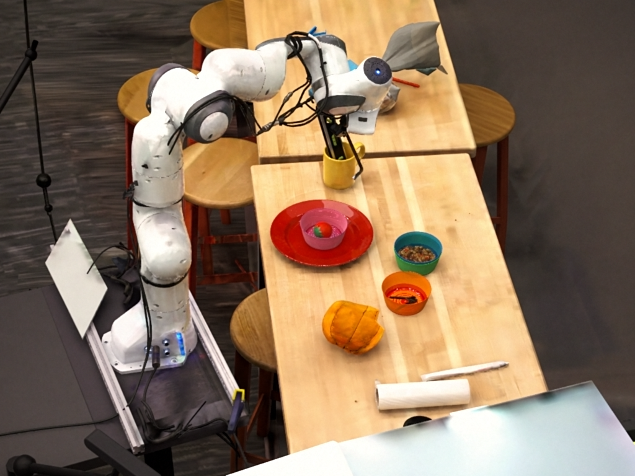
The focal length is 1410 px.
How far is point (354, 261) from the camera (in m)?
3.48
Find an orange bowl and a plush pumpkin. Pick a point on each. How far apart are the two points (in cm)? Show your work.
Orange bowl: pixel (406, 289), depth ≈ 340.2 cm
Plush pumpkin: pixel (347, 333), depth ≈ 315.7 cm
Offset across the image ≈ 17.3 cm
Depth offset = 340.2 - 315.7 = 24.5 cm
Total distance = √(offset across the image² + depth offset²) = √(17.3² + 24.5²) = 30.0 cm
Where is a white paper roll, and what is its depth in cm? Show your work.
Position in the image: (444, 397)
Edge pixels: (375, 394), (469, 394)
Size in pixels = 469 - 375 = 94 px
Real size ≈ 20.8 cm
Distance = focal length × real size / size in pixels = 1410 × 20.8 / 94 = 312.0 cm
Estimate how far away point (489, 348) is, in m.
3.26
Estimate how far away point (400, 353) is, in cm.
324.0
